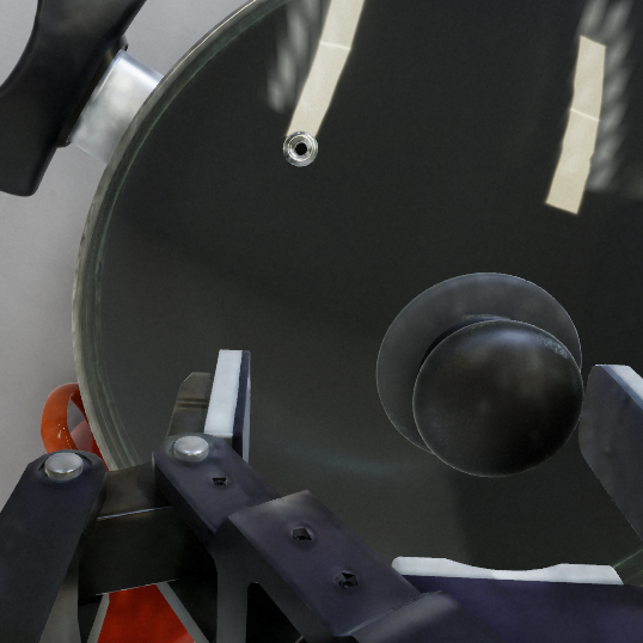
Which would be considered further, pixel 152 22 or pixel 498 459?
pixel 152 22

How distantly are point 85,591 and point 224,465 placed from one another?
0.03 metres

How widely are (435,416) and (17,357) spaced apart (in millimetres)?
231

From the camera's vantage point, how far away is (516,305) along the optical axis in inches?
8.55

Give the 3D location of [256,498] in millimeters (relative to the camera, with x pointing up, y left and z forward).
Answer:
(-25, 9, 107)

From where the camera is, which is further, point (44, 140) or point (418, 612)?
point (44, 140)

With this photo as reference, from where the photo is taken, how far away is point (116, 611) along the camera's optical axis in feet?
1.14

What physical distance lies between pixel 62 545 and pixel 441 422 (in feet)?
0.41

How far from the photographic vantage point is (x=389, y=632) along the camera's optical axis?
0.08 metres

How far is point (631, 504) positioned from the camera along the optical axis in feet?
0.48

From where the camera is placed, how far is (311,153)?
0.21 m

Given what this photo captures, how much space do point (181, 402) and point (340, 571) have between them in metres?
0.06

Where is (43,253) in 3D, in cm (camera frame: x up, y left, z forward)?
(3.1, 12.7, 33.5)

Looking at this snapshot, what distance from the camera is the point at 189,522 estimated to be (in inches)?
4.17

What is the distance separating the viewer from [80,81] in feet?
0.69

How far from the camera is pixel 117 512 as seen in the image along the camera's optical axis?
0.11 metres

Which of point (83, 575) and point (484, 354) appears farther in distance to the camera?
point (484, 354)
